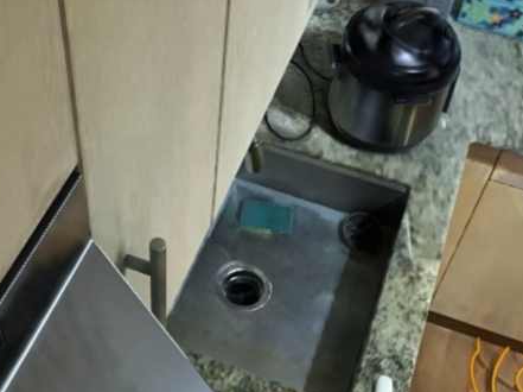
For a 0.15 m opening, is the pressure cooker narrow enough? No
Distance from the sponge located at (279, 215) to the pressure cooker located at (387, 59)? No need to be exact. Approximately 0.4 m
